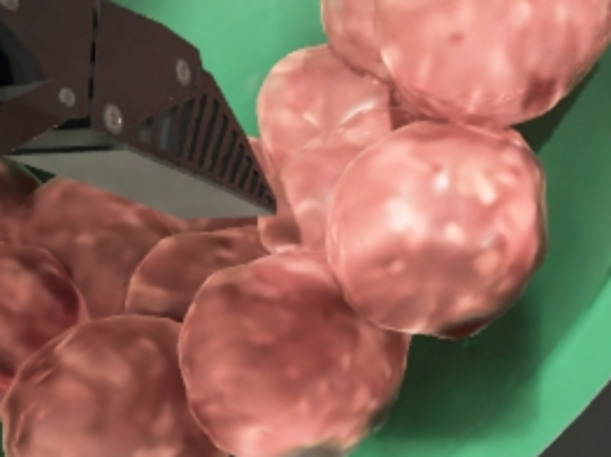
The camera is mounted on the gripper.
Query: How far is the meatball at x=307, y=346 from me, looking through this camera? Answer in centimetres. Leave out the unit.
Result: 21.4
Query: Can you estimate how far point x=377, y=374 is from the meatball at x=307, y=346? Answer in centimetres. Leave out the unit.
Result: 2.3
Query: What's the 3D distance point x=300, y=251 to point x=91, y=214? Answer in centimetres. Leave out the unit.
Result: 10.2
